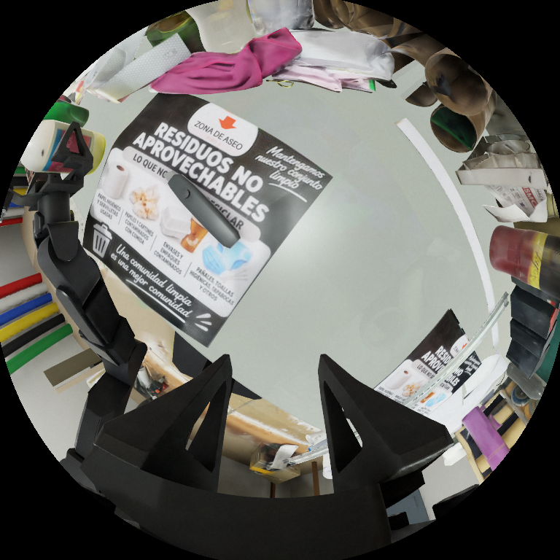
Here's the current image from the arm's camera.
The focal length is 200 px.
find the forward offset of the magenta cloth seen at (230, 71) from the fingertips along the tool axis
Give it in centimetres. Around 14.9cm forward.
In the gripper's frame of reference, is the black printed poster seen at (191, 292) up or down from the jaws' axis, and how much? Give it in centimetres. The gripper should go 3.0cm down.
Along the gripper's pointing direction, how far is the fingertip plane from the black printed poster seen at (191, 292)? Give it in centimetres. 15.8cm or so.
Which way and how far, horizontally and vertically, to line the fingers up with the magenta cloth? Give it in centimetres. Correction is 5.8cm left and 27.5cm up.
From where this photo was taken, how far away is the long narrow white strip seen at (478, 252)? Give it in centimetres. Roughly 22.7cm from the viewpoint.
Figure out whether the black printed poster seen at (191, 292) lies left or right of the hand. Left, as far as I can tell.
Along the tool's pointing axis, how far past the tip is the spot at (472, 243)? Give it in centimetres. Estimated 14.9cm.
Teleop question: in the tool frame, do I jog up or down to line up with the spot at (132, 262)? Move up.
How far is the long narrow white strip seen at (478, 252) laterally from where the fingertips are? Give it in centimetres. Maybe 36.8cm right.
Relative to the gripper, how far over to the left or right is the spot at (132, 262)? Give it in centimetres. I'd say 22.5cm left.
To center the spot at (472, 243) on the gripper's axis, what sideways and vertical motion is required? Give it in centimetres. Move 33.9cm right and 6.0cm up.
